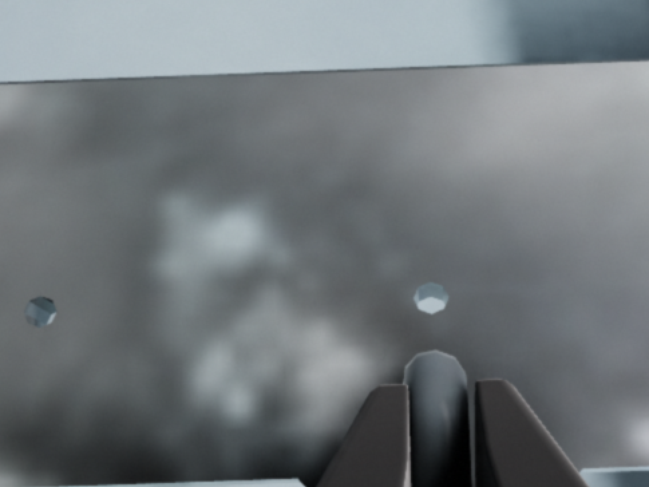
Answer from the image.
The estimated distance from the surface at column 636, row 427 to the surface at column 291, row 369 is 4 centimetres.
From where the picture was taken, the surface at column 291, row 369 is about 13 centimetres away.
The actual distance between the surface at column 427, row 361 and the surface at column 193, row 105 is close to 4 centimetres.
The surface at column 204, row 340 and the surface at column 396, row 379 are 2 centimetres apart.
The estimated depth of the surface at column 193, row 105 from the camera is 14 centimetres.
